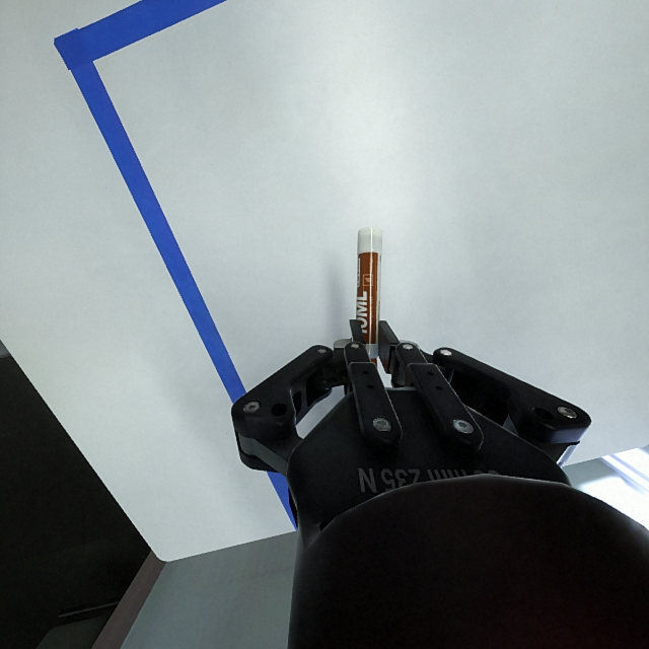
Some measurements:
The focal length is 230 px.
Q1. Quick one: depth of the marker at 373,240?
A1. 6.3 in

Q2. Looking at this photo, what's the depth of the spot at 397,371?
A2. 5.0 in

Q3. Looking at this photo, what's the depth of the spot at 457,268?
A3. 10.0 in

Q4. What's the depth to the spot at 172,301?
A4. 10.5 in

